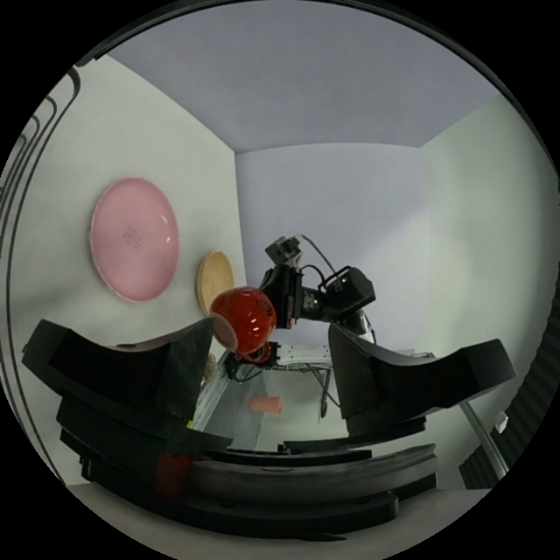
### if the hand moves 8 cm straight ahead, does it still fall short of the pink plate seen at (133, 246)
yes

### Can you see if the red mug is left of the fingertips?
yes

### What's the approach distance from the fingertips to the red mug, in centimetres? Answer in a sentence.
Depth-wise, along the approach, the red mug lies in front of the fingers by 5.1 cm.

### In this picture, the pink plate seen at (133, 246) is left of the gripper or right? Answer in a sentence.
To line up with the pink plate seen at (133, 246), the gripper must shift left.

### How far should I advance the hand so its fingertips are level with point (72, 215), in centimetres? Answer in a sentence.
For the fingertips to be even with point (72, 215), the arm must advance 8.0 cm.

### Would a move to the left bring the gripper in line with point (72, 215)?
yes

### How should I move, left or right, to get my gripper in line with point (73, 267)? Answer in a sentence.
Point (73, 267) lies to the gripper's left.

